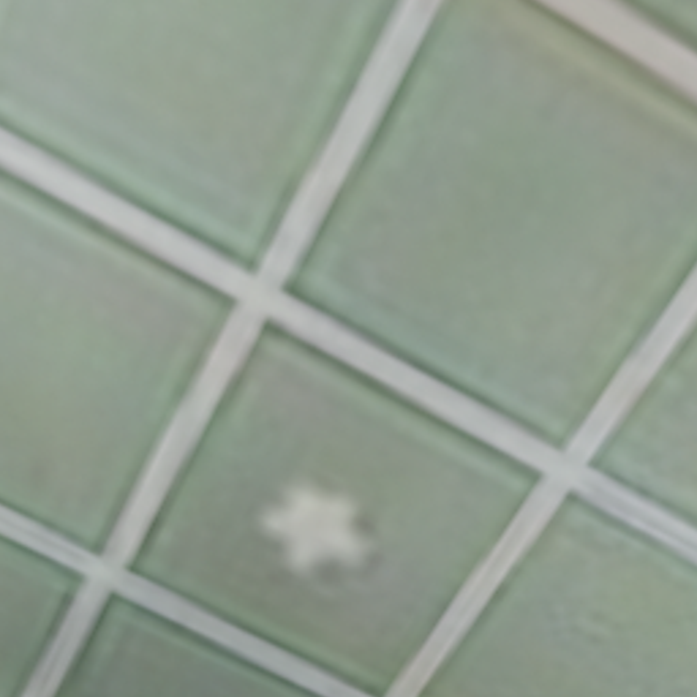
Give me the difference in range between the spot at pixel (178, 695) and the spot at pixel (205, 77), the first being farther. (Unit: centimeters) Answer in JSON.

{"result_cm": 3}

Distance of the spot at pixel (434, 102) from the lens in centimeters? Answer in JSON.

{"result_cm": 15}

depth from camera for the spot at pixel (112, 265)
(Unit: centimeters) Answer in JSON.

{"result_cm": 16}

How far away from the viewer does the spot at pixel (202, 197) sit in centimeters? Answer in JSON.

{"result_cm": 15}

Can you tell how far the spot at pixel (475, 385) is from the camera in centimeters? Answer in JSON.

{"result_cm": 16}

